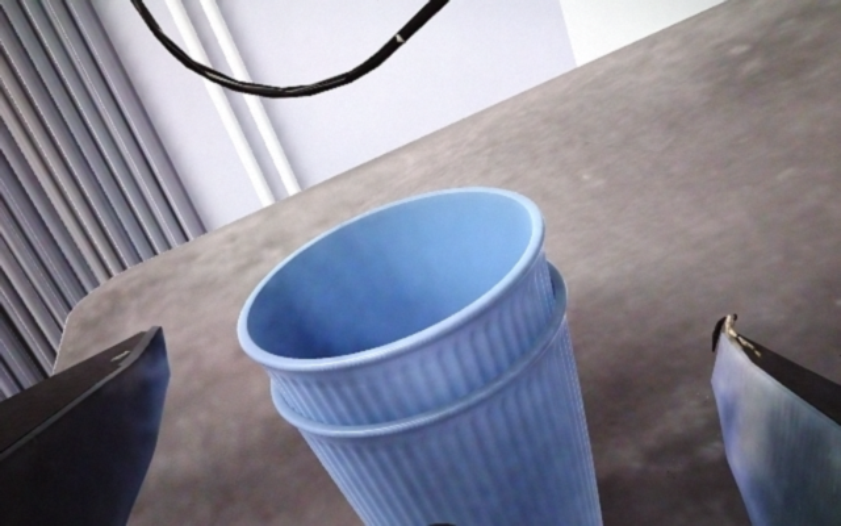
> How far forward must the end effector still travel before its fingertips come level with the blue cup seen at (417,326)?
Roughly 107 millimeters
> Along the gripper frame's vertical axis, how far is the surface at (359,412) from where the gripper points?
36 millimeters down
> Does aligning the hand with the surface at (258,405) involve moving right?
No
> On which side, left or right, of the fingers is the surface at (260,295)?
Left
> The surface at (359,412) is on the left or the right of the end effector?
Left
> Forward gap along the gripper's axis between gripper tips and the surface at (359,412)?
Roughly 36 millimeters
